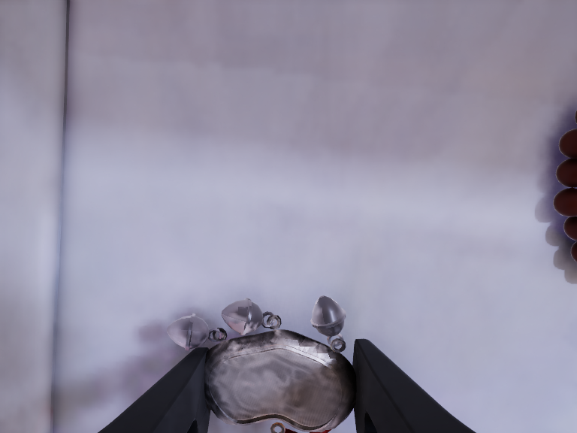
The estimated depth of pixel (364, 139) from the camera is 4.2 in.
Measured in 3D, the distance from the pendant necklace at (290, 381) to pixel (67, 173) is 3.2 in.
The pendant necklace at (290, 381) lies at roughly 3.2 in from the camera.
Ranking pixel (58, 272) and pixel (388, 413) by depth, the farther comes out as pixel (58, 272).
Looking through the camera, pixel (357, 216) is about 4.3 in away.
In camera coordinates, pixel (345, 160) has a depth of 4.2 in.
